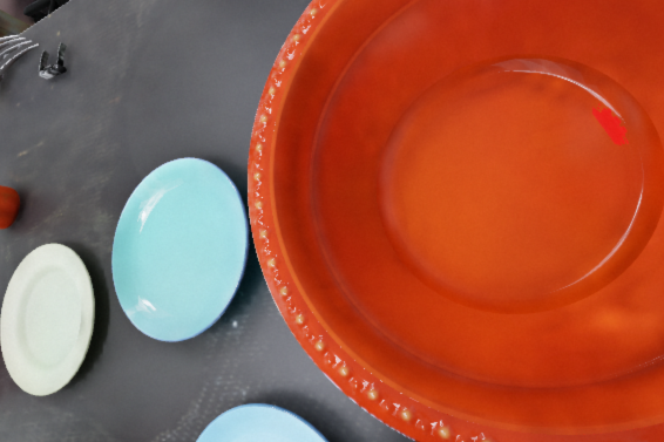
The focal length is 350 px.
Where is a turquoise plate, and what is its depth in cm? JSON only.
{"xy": [163, 235], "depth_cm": 20.6}
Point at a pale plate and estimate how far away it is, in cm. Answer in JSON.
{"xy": [48, 277], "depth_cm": 24.3}
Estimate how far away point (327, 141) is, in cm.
14.4
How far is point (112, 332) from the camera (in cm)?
21.8
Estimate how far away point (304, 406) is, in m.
0.166
